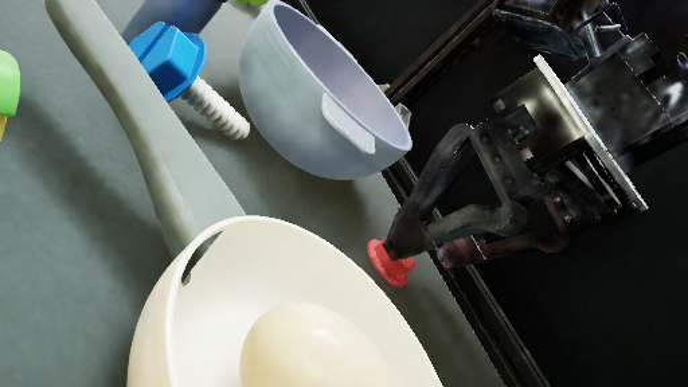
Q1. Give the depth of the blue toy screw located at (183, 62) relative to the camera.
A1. ~7.8 in.

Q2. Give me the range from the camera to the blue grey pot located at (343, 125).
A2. ~9.1 in.

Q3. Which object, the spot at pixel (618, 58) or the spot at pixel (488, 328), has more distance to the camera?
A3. The spot at pixel (488, 328).

